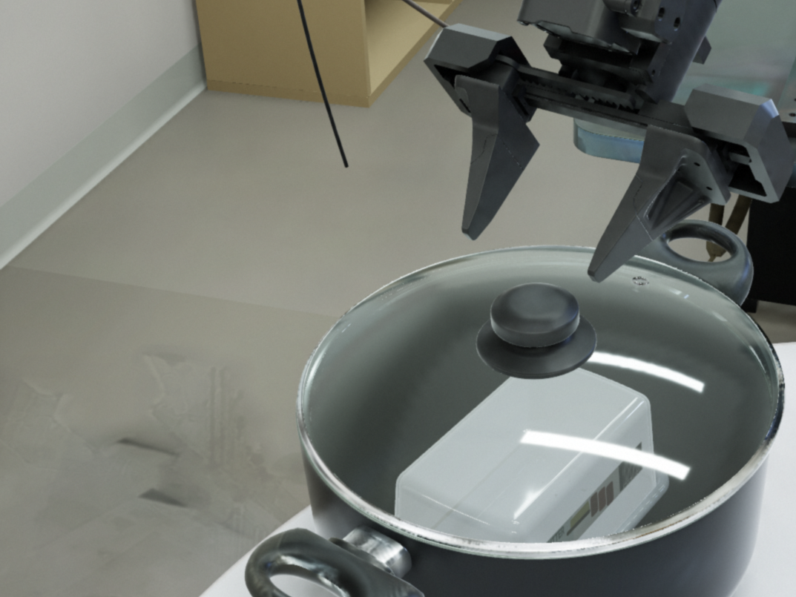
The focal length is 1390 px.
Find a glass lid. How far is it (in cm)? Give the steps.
Pixel: (441, 420)
Endpoints: (296, 401), (785, 401)
Size in pixels = 785 − 296 = 489 px
Real size ≈ 24.4 cm
Distance = focal length × real size ÷ size in pixels = 1390 × 24.4 ÷ 489 = 69.4 cm
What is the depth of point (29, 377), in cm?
215.6
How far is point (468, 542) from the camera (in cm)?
61.8
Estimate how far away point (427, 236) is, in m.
2.49
